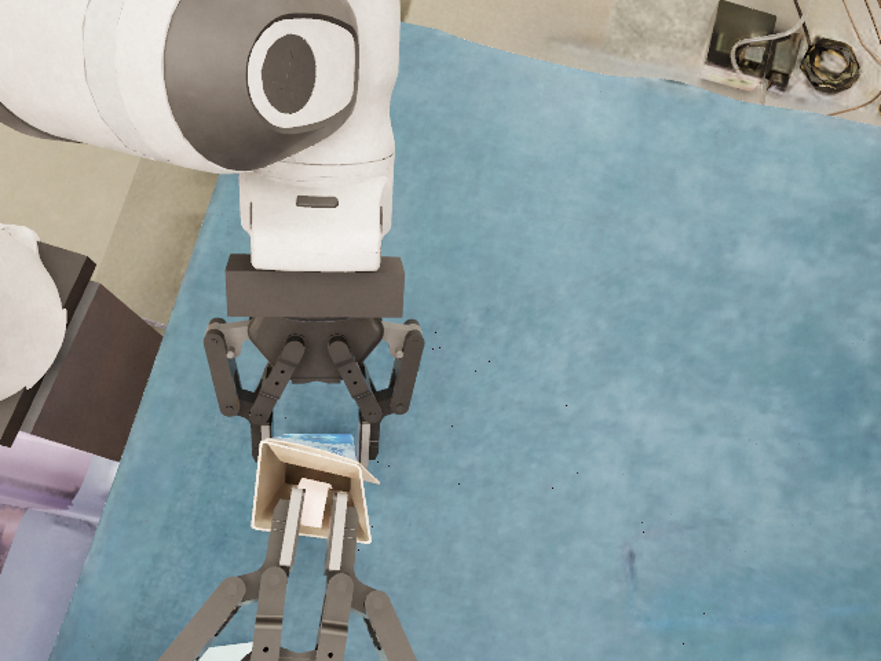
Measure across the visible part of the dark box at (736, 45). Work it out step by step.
Actual span ≈ 12.6 cm
Edge pixels: (706, 39), (769, 53)
Span in pixels = sqrt((769 - 706)^2 + (53 - 39)^2) = 65 px
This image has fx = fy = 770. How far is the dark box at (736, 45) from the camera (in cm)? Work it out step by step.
Distance from the camera = focal length * actual span / span in pixels = 770 * 12.6 / 65 = 149.3 cm
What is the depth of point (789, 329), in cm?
68.0
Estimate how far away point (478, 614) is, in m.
0.608
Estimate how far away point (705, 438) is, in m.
0.651
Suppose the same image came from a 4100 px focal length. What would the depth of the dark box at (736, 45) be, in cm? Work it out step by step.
Distance from the camera = focal length * actual span / span in pixels = 4100 * 12.6 / 65 = 794.8 cm
